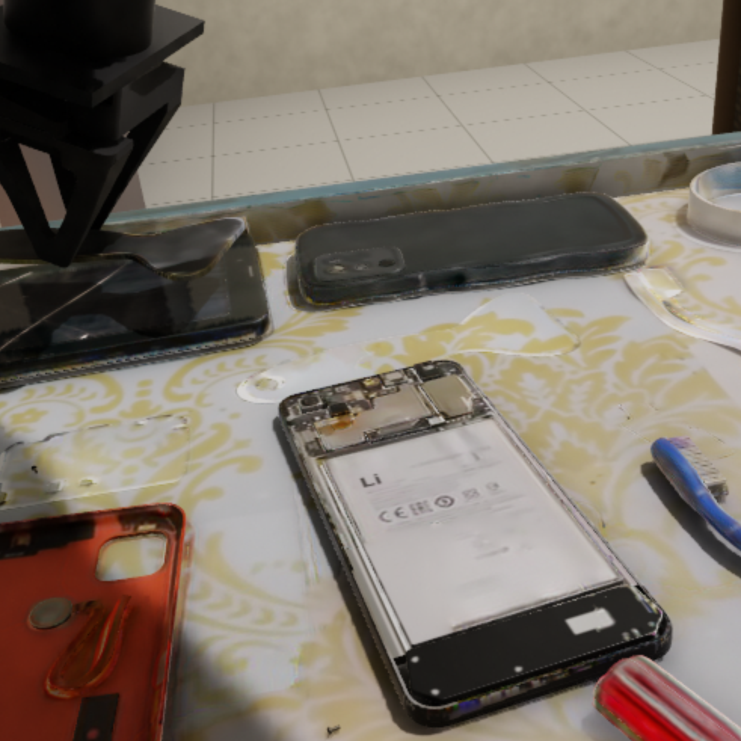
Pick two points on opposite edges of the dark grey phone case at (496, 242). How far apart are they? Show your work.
Actual span ~ 17.0 cm
Edges: (295, 269), (641, 224)
Span in the image = sqrt((641 - 295)**2 + (269 - 224)**2) = 349 px
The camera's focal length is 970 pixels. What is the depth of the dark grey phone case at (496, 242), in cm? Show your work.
Distance = focal length * actual span / span in the image = 970 * 17.0 / 349 = 47.2 cm
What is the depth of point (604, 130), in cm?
221.3
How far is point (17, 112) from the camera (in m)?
0.37
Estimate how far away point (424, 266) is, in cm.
45.5
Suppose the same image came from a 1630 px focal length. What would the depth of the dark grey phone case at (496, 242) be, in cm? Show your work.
Distance = focal length * actual span / span in the image = 1630 * 17.0 / 349 = 79.4 cm
